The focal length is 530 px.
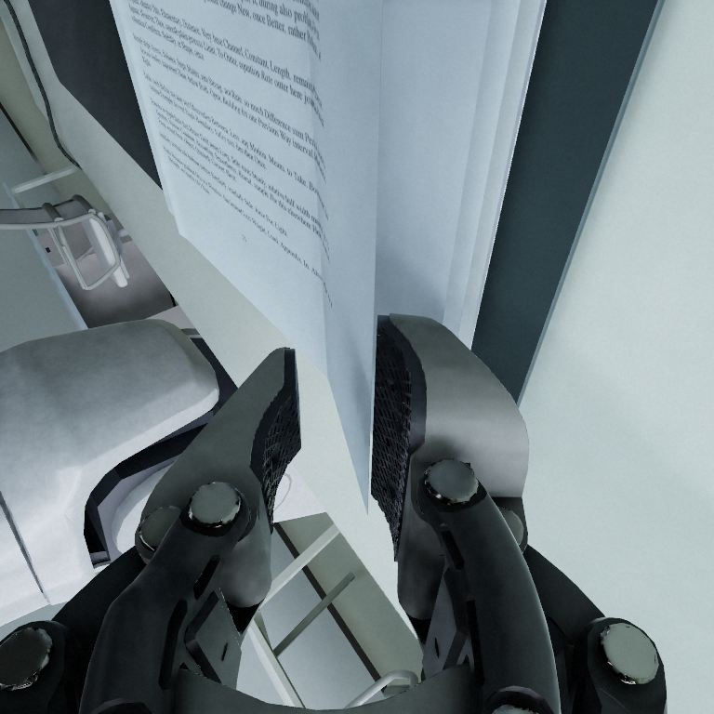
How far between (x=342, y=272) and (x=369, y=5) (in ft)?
0.21

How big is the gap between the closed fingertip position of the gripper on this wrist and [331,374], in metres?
0.06

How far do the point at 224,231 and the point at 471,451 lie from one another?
164 mm

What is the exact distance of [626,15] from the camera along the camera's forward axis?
7.1cm

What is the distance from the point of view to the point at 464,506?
7.8 cm

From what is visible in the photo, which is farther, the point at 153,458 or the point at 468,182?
the point at 153,458

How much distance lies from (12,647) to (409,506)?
0.06 metres

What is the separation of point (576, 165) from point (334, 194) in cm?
5.4

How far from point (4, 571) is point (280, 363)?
0.44m

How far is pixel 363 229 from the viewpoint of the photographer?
99 mm

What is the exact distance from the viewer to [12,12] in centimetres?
49.1

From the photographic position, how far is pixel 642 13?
69mm

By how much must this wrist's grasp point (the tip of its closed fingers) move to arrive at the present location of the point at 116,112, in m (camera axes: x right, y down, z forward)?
(-0.144, -0.151, 0.197)

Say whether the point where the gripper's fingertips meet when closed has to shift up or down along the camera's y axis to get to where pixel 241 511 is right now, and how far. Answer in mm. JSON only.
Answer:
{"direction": "down", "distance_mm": 25}

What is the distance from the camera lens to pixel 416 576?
0.09 meters

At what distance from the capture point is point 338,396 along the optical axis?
17.8 centimetres

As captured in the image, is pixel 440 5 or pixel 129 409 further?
pixel 129 409

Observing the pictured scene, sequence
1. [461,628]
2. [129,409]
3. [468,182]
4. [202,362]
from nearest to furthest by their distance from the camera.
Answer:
[461,628], [468,182], [129,409], [202,362]

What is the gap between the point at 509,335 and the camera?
4.61 inches

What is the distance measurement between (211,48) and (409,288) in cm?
10.0

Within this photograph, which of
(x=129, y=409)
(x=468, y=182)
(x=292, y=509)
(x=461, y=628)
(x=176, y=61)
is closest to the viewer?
(x=461, y=628)

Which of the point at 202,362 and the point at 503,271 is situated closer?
the point at 503,271

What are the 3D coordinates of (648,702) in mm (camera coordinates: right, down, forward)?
(40, 47, 72)

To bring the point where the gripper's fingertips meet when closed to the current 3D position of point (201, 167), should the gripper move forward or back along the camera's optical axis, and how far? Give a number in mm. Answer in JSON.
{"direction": "forward", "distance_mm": 74}

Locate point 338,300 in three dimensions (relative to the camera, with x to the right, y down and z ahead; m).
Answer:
(-0.005, -0.015, 0.142)

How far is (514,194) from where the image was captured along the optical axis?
99 millimetres

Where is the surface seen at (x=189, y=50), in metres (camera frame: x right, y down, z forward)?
(-0.054, -0.098, 0.169)
